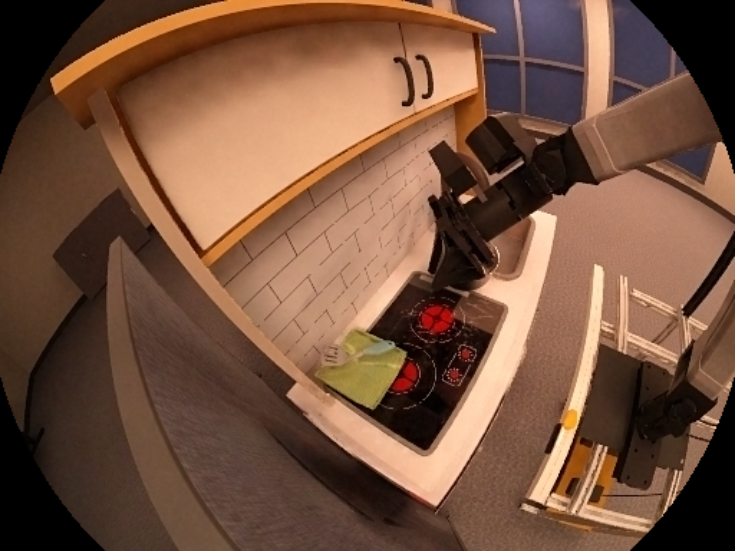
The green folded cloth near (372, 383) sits 356 millimeters from the camera.
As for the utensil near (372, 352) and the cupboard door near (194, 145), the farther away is the utensil.
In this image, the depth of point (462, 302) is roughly 429 millimeters.
